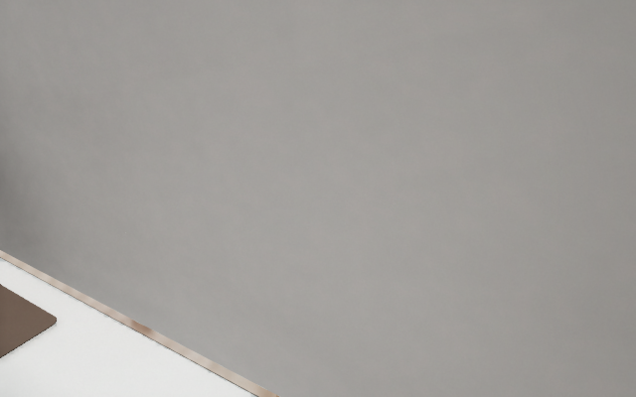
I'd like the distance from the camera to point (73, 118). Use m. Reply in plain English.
Somewhere near 0.425 meters.
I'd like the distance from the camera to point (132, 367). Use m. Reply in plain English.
Somewhere near 0.487 meters.
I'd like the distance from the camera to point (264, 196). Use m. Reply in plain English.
Somewhere near 0.331 meters.
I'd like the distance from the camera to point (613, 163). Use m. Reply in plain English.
Somewhere near 0.208 meters.
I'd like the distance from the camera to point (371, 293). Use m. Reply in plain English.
Somewhere near 0.312 meters.
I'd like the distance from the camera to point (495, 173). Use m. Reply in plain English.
Somewhere near 0.238 meters.
